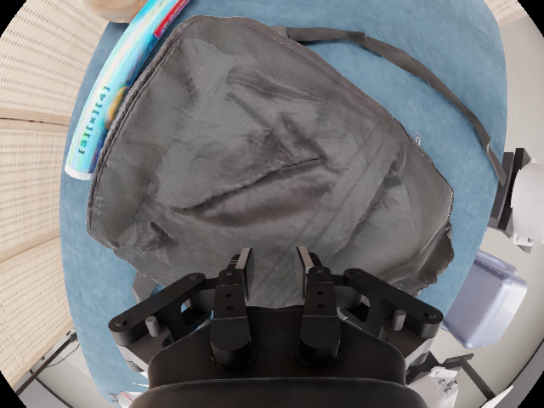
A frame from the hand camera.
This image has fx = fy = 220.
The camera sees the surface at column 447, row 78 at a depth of 0.214 m.
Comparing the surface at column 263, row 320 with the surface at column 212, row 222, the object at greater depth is the surface at column 212, row 222.
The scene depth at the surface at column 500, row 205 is 0.254 m.
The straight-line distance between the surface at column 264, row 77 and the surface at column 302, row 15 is 0.136 m.
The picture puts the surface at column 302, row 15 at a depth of 0.205 m.
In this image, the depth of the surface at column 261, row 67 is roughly 0.173 m.
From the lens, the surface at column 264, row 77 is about 0.174 m away.
